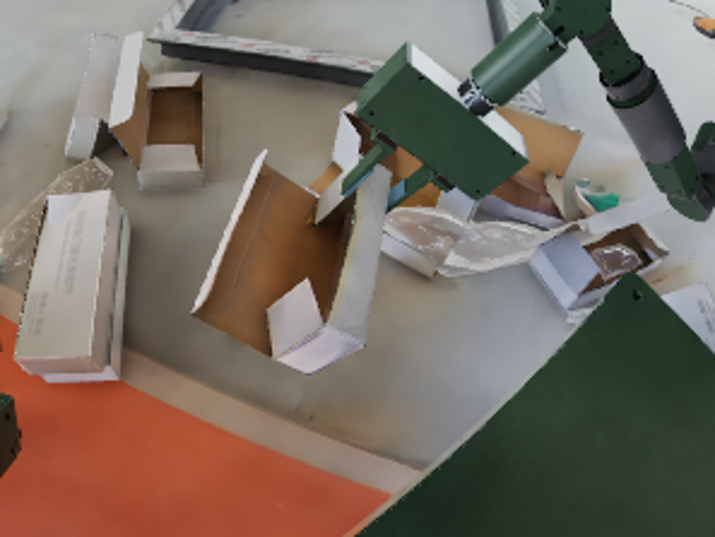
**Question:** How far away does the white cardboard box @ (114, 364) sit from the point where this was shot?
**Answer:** approximately 539 millimetres

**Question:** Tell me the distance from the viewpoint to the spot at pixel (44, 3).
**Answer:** approximately 962 millimetres

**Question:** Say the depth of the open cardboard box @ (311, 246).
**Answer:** approximately 586 millimetres

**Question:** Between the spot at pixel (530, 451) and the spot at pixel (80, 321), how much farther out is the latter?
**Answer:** approximately 163 millimetres

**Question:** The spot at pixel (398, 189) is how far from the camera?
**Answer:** approximately 551 millimetres

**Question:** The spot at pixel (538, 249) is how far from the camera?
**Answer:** approximately 721 millimetres

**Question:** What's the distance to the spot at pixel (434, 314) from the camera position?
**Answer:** approximately 681 millimetres

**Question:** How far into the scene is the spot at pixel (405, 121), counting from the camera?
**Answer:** approximately 461 millimetres

